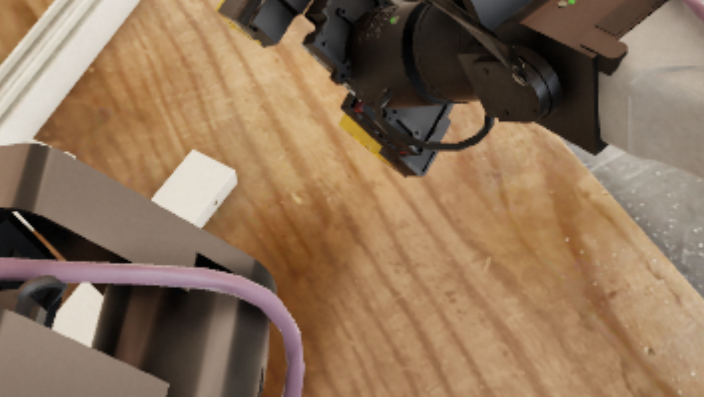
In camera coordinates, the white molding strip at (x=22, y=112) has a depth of 96 cm.
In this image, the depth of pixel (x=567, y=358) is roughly 86 cm.
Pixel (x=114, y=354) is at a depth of 42 cm.
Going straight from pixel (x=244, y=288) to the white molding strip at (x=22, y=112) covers 59 cm.
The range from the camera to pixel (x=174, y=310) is 42 cm.
